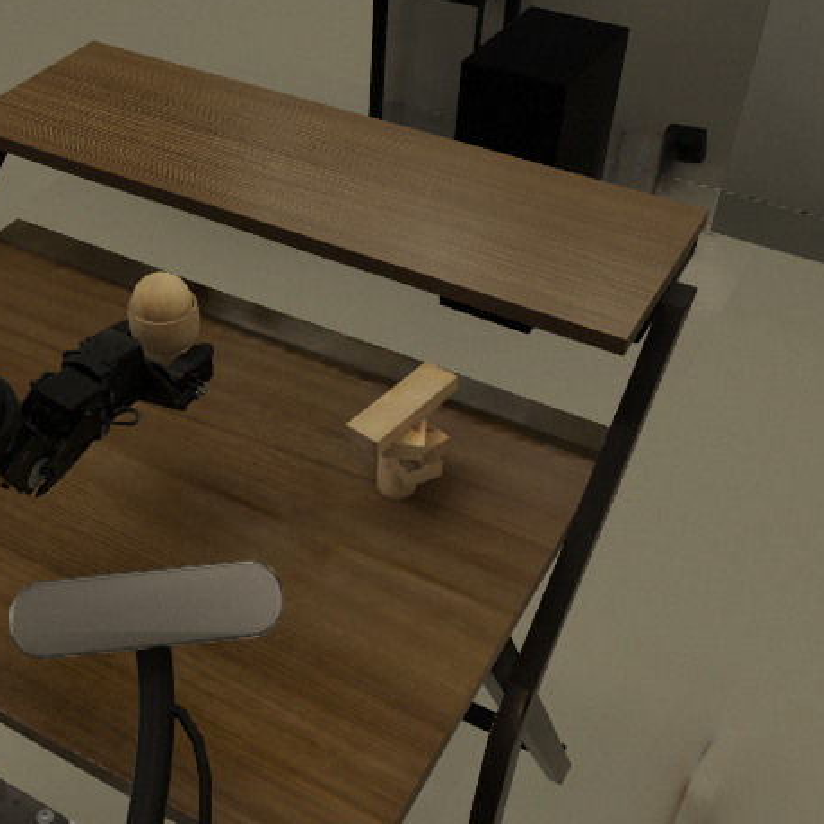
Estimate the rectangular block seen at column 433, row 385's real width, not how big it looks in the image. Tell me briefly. Approximately 0.032 metres.
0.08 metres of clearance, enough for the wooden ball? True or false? true
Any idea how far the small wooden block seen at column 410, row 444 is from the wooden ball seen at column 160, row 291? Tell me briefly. 0.206 metres or so.
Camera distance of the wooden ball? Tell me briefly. I'd estimate 0.815 metres.
